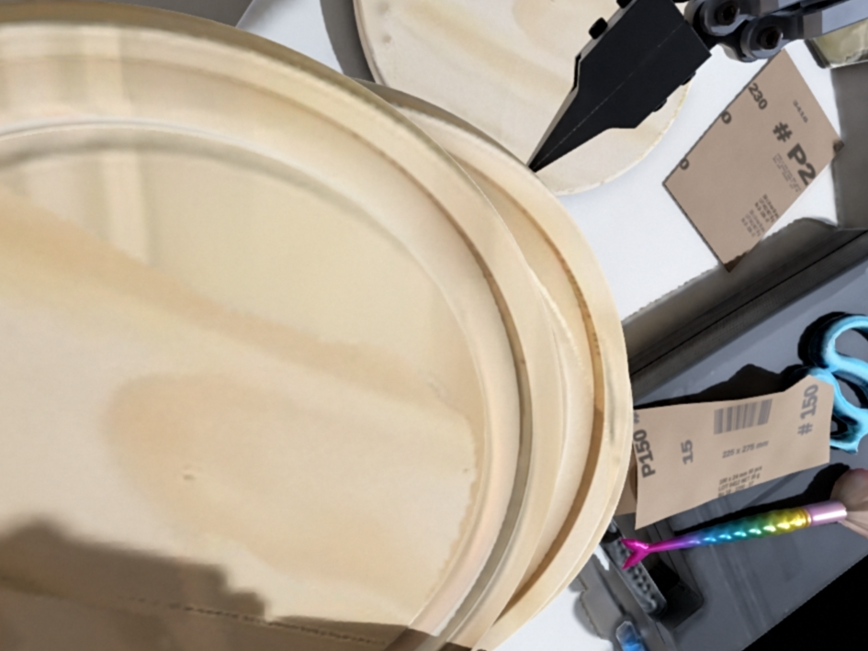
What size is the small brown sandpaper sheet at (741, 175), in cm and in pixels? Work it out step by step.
Real size ≈ 12.8 cm
Endpoints: (695, 226), (814, 96)
Apparent size = √((814 − 695)² + (226 − 96)²) = 176 px
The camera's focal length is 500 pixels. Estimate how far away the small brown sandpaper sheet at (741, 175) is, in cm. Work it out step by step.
Depth = focal length × real size ÷ apparent size = 500 × 12.8 ÷ 176 = 36.4 cm
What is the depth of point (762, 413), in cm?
30.2
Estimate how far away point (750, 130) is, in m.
0.346
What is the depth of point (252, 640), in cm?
13.6
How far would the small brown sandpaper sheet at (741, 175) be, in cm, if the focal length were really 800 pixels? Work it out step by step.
Depth = focal length × real size ÷ apparent size = 800 × 12.8 ÷ 176 = 58.2 cm
